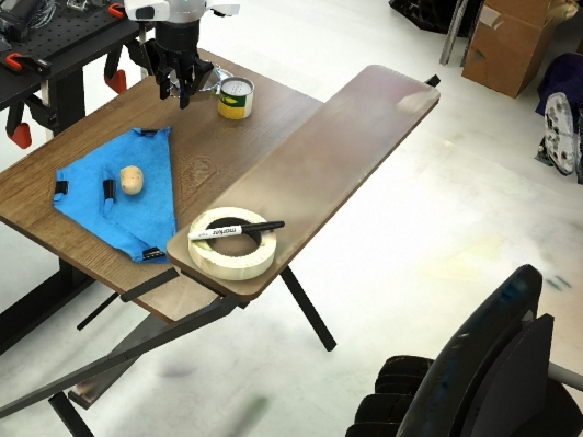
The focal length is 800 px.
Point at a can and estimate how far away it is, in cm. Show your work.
Pixel: (236, 108)
Edge pixels: (218, 103), (250, 106)
Span in the image = sqrt((250 - 218)**2 + (106 - 103)**2) = 32 px
Actual span ~ 6.2 cm
Depth = focal length * actual span / span in the image = 800 * 6.2 / 32 = 155.0 cm
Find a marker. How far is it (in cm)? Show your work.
Pixel: (215, 231)
Edge pixels: (188, 236), (240, 229)
Span in the image = sqrt((240 - 188)**2 + (236 - 229)**2) = 52 px
Actual span ~ 7.1 cm
Depth = focal length * actual span / span in the image = 800 * 7.1 / 52 = 109.2 cm
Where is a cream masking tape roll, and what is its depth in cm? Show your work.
Pixel: (230, 267)
Edge pixels: (194, 262), (274, 252)
Span in the image = sqrt((274 - 194)**2 + (262 - 252)**2) = 81 px
Actual span ~ 10.7 cm
Depth = focal length * actual span / span in the image = 800 * 10.7 / 81 = 105.7 cm
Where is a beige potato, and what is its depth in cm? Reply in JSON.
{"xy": [133, 182], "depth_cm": 129.4}
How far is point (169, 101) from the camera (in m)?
1.535
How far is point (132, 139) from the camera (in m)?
1.433
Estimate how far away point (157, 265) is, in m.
1.217
